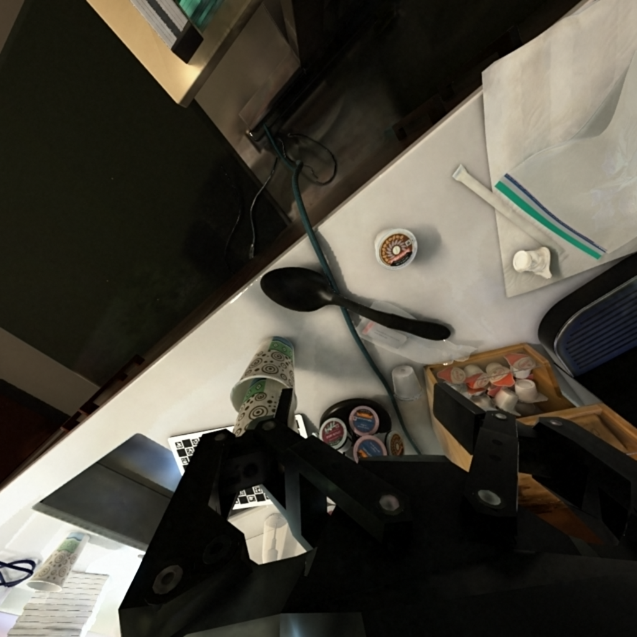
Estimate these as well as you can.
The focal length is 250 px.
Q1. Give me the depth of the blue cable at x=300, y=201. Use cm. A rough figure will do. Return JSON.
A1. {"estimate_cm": 33}

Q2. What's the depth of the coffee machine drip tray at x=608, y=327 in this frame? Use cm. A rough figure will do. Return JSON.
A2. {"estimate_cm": 35}

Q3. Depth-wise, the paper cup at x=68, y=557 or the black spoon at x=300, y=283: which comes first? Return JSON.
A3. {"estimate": "black spoon"}

